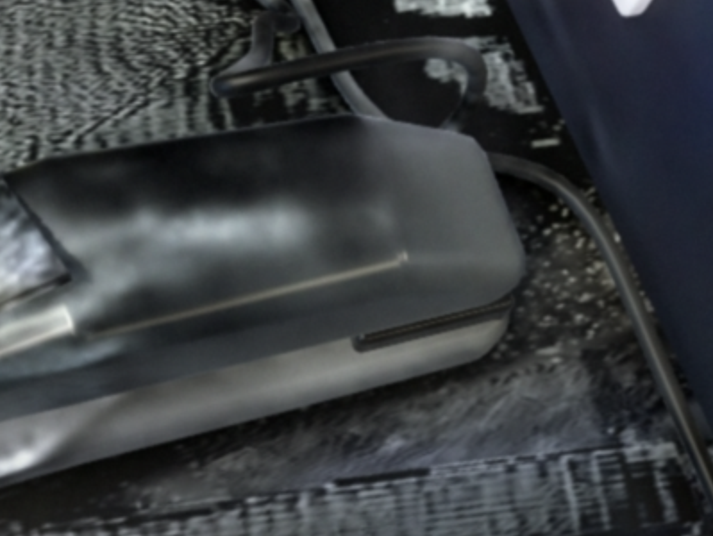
Of the spot at (x=27, y=295) and the spot at (x=703, y=376), the camera is closer to the spot at (x=27, y=295).
Of the spot at (x=15, y=435) and the spot at (x=520, y=65), the one in front from the camera's view is the spot at (x=15, y=435).
For the spot at (x=558, y=13) versus the spot at (x=415, y=374), the deeper object is the spot at (x=558, y=13).
